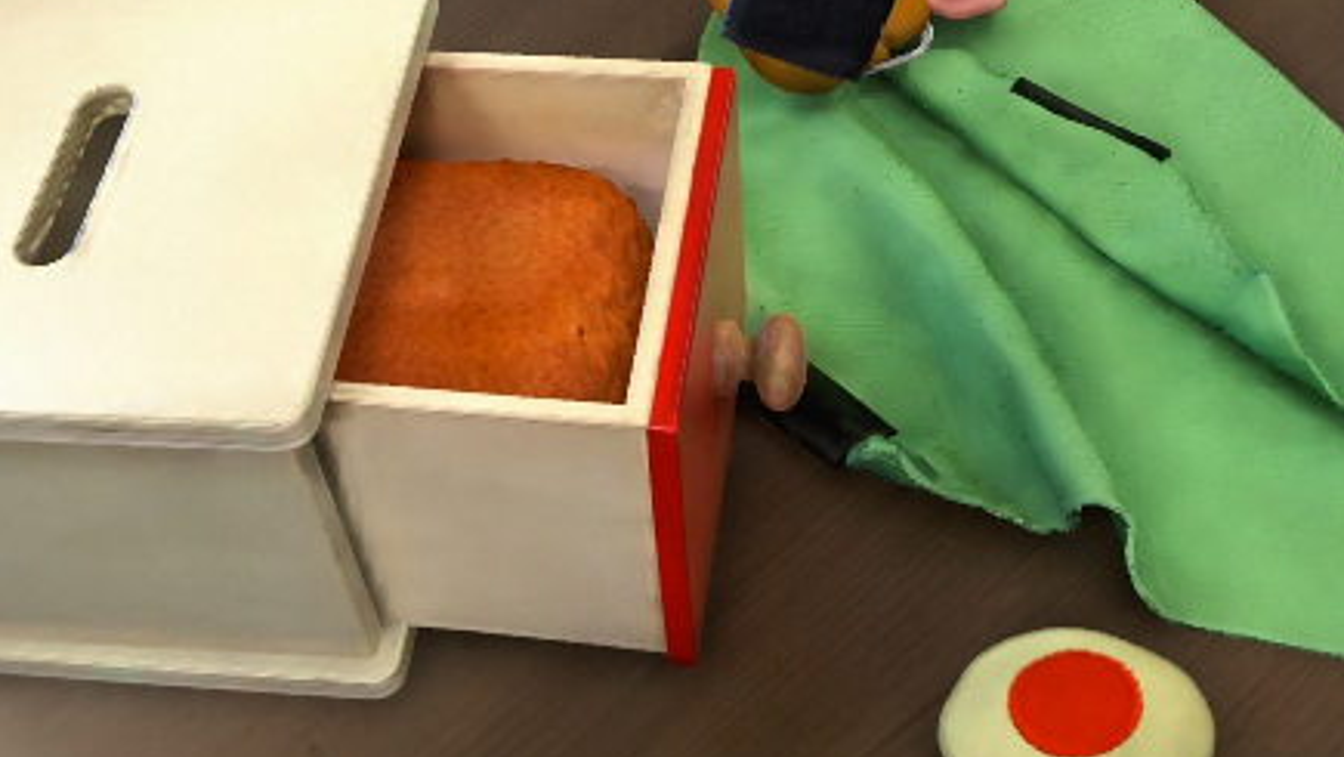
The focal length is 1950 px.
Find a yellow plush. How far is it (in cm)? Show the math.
Position in the image: (1048, 696)
Edge pixels: (939, 741), (1214, 741)
Size in pixels = 1214 - 939 = 275 px
Real size ≈ 5.6 cm
Depth = focal length * real size / size in pixels = 1950 * 5.6 / 275 = 39.7 cm
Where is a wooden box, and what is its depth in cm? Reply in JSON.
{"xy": [134, 298], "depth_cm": 42.7}
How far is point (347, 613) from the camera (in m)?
0.460
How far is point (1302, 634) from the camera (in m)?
0.444
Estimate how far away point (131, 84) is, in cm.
47.7
